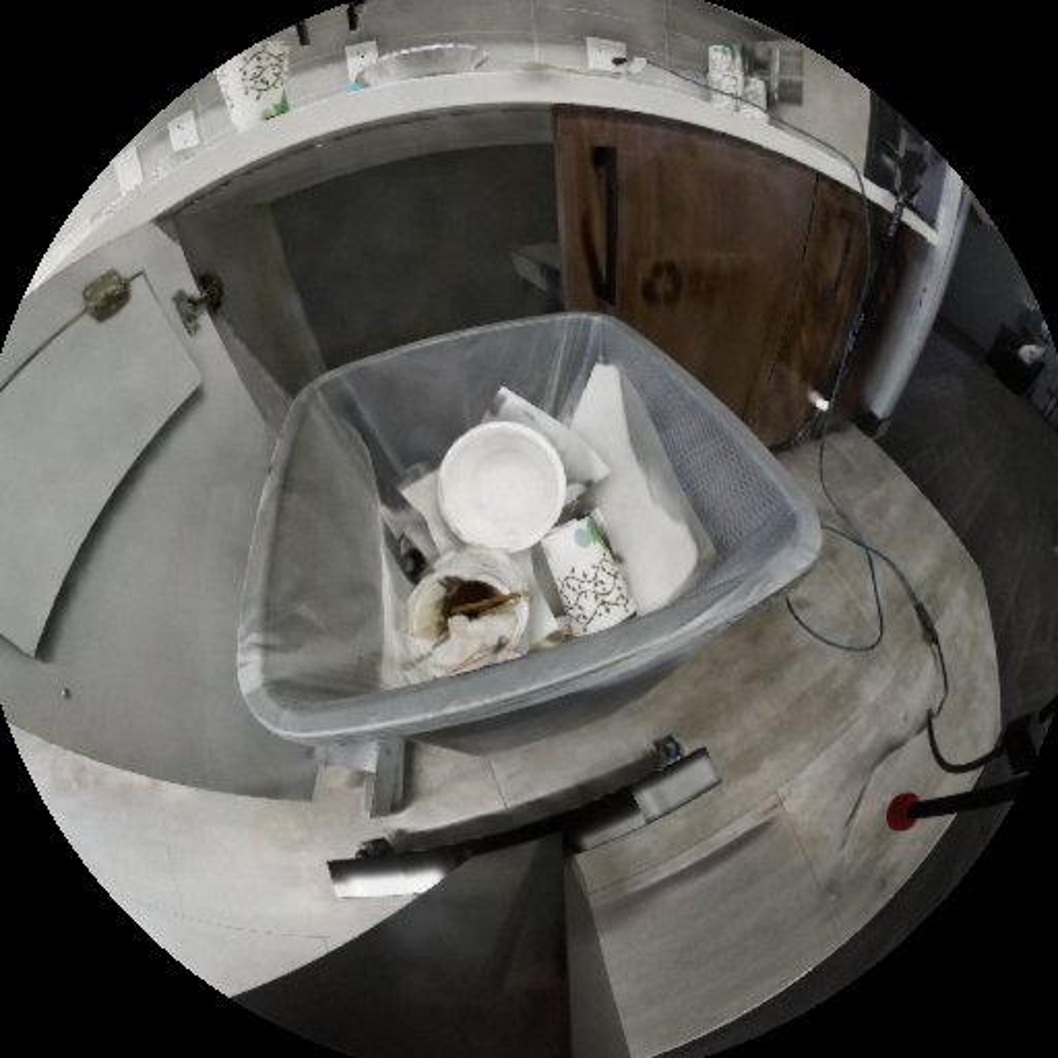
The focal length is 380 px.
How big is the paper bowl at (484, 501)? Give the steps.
Actual size: about 15.3 cm
Edges: (455, 532), (547, 441)
Size in the image = sqrt((547 - 455)^2 + (532 - 441)^2) = 129 px
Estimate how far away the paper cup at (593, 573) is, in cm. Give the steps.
Actual size: about 7.0 cm
Edges: (558, 591), (615, 563)
Size in the image = sqrt((615 - 558)^2 + (591 - 563)^2) = 64 px
Depth = focal length * actual size / size in the image = 380 * 7.0 / 64 = 41.6 cm
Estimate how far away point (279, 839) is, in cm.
47.9
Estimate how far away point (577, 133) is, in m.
0.27
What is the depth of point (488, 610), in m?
0.42
